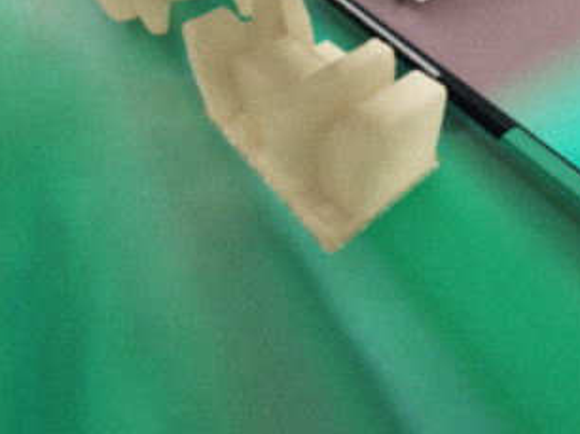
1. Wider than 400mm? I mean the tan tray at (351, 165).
No
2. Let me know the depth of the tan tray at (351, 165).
Its depth is about 218mm.
